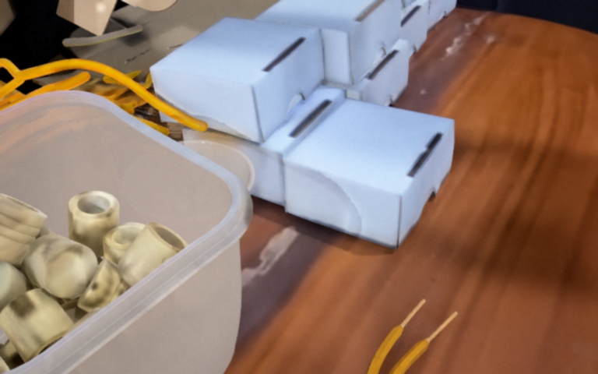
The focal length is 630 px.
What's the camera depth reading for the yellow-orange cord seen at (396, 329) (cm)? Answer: The scene depth at the yellow-orange cord seen at (396, 329) is 26.5 cm.
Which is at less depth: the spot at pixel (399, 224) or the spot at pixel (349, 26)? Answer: Of the two, the spot at pixel (399, 224) and the spot at pixel (349, 26), the one nearest the camera is the spot at pixel (399, 224).
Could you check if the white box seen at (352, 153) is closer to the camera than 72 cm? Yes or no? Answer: yes
